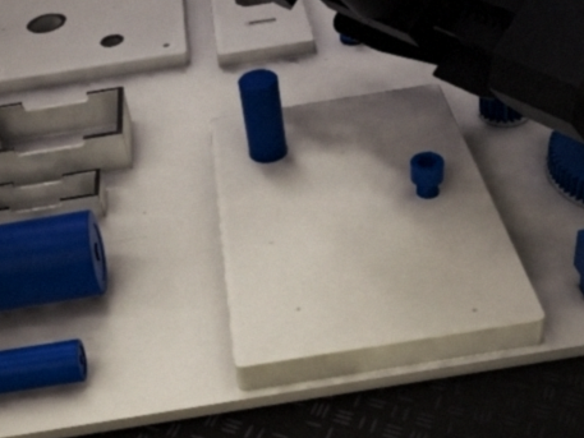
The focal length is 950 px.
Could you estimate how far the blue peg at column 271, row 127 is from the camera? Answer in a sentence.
I'd say 39.1 cm.
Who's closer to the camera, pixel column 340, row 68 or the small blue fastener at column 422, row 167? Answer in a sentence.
That's the small blue fastener at column 422, row 167.
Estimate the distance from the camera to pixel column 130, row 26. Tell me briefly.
Depth: 51.6 cm.
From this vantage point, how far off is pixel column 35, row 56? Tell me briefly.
About 50.1 cm from the camera.
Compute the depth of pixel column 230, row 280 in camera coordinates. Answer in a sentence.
Its depth is about 34.8 cm.
